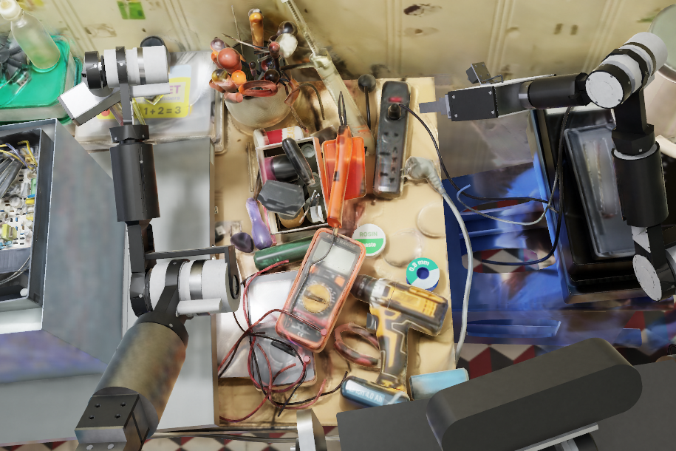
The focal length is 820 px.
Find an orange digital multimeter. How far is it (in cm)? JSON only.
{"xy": [319, 295], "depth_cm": 131.4}
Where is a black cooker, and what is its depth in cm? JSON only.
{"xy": [613, 288], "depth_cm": 150.0}
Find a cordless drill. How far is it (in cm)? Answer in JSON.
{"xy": [388, 300], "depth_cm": 134.8}
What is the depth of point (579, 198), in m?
1.462
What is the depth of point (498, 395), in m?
0.610
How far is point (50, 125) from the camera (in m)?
1.221
